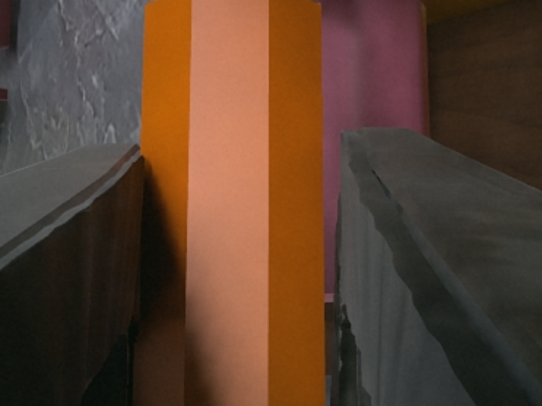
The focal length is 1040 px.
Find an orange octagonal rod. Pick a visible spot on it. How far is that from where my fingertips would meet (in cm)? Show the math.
Where the fingertips would meet: pixel (241, 227), depth ≈ 7.6 cm
Orange octagonal rod: pixel (222, 284), depth ≈ 6.3 cm
Forward = object depth - fingertip depth = 6.3 - 7.6 = -1.3 cm
Right of the fingertips ≈ -0.1 cm
Down from the fingertips ≈ 0.2 cm
Total distance = √(forward² + right² + down²) = √((-1.3)² + (-0.1)² + 0.2²) = 1.3 cm
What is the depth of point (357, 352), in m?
0.065
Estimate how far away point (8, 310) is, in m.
0.035
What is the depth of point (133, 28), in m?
0.237
